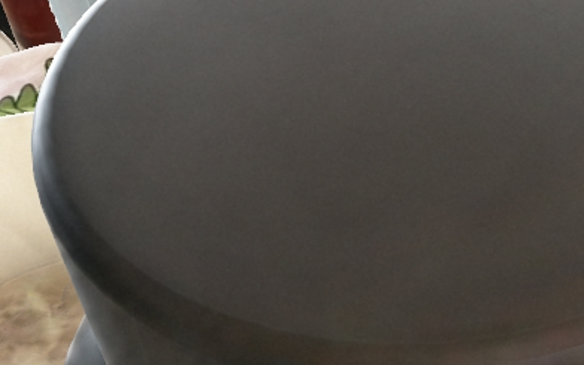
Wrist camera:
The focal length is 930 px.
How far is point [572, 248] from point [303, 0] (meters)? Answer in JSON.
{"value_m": 0.027}
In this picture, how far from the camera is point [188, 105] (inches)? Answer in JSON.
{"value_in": 2.2}
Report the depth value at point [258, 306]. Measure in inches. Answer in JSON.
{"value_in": 1.8}
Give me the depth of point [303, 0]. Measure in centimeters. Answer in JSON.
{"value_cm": 6.3}
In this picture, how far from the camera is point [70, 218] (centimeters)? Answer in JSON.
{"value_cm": 5.1}
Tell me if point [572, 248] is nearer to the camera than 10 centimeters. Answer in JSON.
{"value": true}
